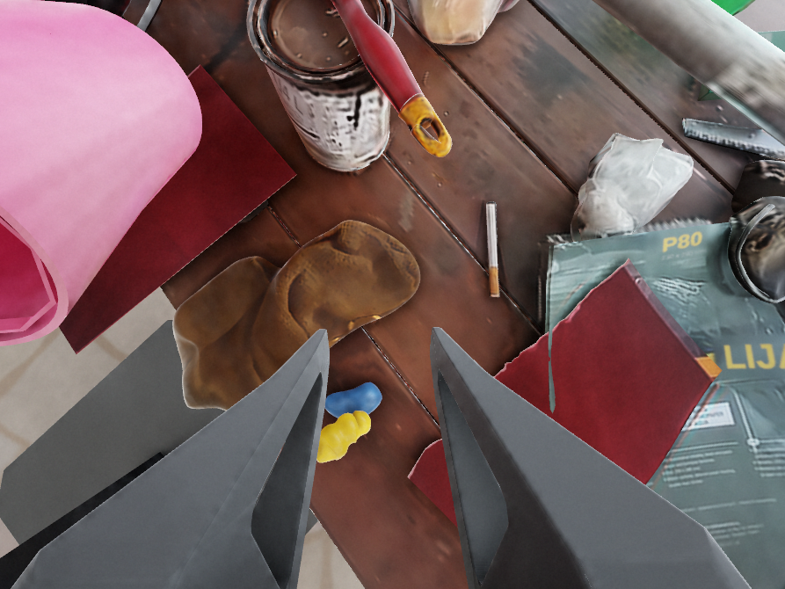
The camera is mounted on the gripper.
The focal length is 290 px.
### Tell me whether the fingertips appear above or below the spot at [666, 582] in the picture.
Above.

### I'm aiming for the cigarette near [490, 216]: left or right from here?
Right.

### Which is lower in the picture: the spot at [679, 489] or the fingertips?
The spot at [679, 489].

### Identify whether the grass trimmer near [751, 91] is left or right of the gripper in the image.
Right.

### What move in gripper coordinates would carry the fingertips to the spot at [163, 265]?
Left 175 mm, down 38 mm, forward 127 mm.

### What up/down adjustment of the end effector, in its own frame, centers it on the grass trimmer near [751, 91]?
Up 84 mm.

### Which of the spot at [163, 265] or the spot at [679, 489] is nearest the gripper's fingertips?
The spot at [163, 265].

